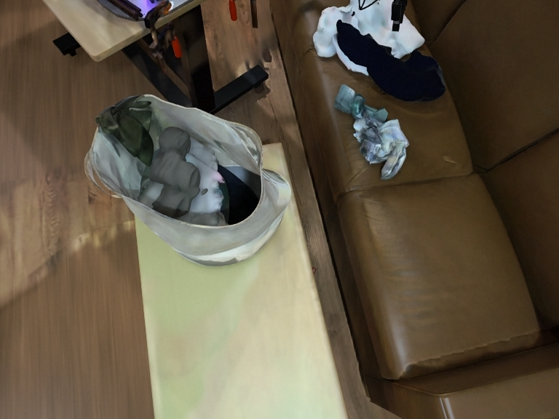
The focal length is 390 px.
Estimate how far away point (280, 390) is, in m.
1.04
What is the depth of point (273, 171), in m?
1.25
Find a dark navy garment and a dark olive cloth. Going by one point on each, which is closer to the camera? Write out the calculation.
Dark navy garment: pixel (411, 83), depth ~ 132.7 cm
Dark olive cloth: pixel (132, 134), depth ~ 98.8 cm
Compare the depths: 98.8 < 132.7
Closer: dark olive cloth
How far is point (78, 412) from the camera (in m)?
1.38
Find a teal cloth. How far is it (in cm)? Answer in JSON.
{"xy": [344, 104], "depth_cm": 130.7}
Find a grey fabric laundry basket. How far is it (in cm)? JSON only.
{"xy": [274, 197], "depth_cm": 95.3}
